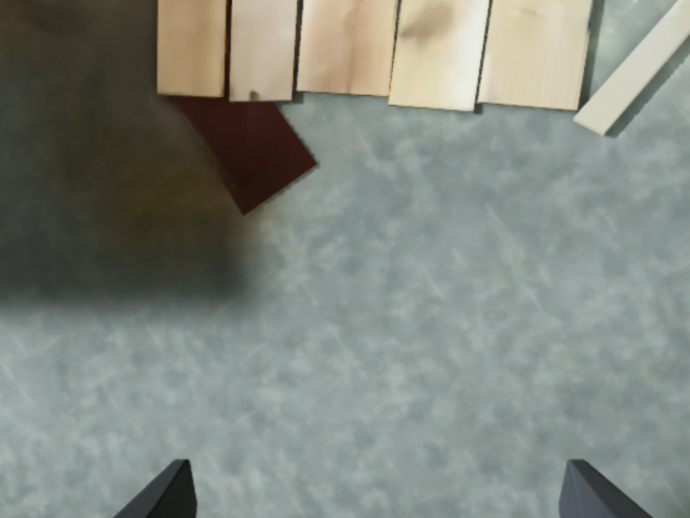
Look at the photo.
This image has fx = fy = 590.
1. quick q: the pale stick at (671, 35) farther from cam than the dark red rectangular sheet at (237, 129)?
No.
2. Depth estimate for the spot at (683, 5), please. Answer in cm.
It's about 38.5 cm away.
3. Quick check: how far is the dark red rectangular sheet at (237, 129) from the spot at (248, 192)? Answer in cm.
Roughly 4.9 cm in a straight line.
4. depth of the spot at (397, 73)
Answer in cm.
Close to 42.7 cm.
